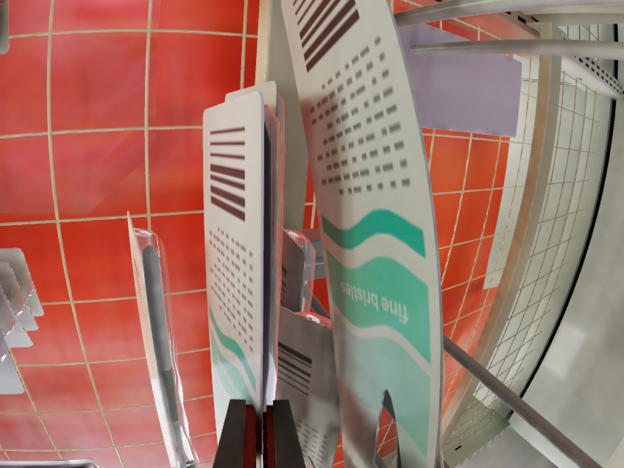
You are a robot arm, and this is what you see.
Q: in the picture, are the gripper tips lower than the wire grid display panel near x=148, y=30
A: Yes.
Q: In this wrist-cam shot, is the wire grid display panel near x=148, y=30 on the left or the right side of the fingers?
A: Left.
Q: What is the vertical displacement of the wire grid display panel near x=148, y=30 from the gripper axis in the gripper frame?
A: 16.2 cm up.
